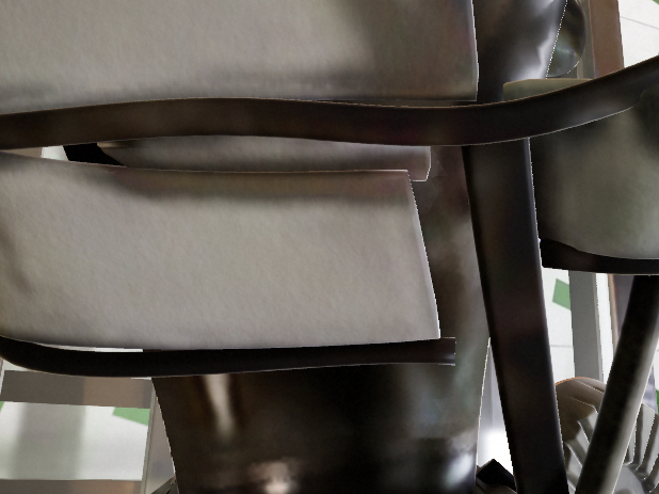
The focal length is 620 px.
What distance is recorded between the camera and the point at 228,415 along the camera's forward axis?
8.3 centimetres

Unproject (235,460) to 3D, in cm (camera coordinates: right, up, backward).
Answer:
(-1.3, -2.9, -8.3)

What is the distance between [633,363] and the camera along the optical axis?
0.065 m

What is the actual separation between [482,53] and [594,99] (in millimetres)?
28

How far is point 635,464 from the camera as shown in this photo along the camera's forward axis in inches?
9.75

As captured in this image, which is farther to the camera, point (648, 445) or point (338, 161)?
point (648, 445)

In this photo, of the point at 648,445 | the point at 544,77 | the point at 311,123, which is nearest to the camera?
the point at 311,123

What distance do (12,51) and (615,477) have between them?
7.6 centimetres

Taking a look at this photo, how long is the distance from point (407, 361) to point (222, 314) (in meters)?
0.020

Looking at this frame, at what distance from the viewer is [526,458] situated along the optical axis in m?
0.070

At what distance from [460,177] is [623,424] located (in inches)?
1.35

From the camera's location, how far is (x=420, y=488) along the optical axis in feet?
0.287

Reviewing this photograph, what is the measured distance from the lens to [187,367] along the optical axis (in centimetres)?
6.5

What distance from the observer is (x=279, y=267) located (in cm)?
6.1

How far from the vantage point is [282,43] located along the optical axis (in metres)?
0.054

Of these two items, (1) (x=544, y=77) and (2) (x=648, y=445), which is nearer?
(1) (x=544, y=77)

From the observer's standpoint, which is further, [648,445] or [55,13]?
[648,445]

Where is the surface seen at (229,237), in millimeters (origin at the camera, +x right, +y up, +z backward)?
(-10, 1, -60)

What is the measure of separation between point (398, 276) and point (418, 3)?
0.081 feet

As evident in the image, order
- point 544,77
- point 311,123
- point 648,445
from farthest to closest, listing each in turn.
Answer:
point 648,445 > point 544,77 > point 311,123

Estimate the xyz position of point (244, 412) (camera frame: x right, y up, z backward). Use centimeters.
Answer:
(-1.1, -2.2, -8.3)

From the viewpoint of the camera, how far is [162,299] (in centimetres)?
6.3
